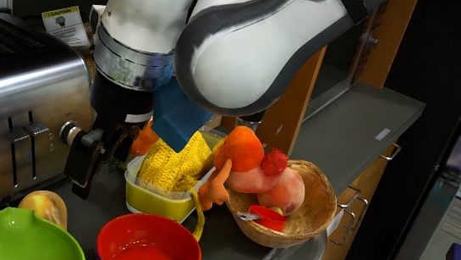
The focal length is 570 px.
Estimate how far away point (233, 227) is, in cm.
92.0
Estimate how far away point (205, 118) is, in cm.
59.9
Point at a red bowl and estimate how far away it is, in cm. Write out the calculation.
Pixel: (171, 255)
Endpoints: (96, 250), (200, 250)
Span in pixels = 200 - 96 = 104 px
Real span ≈ 14.0 cm
Distance from the camera = focal length · real span / span in pixels = 570 · 14.0 / 104 = 76.7 cm
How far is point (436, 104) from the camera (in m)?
1.54
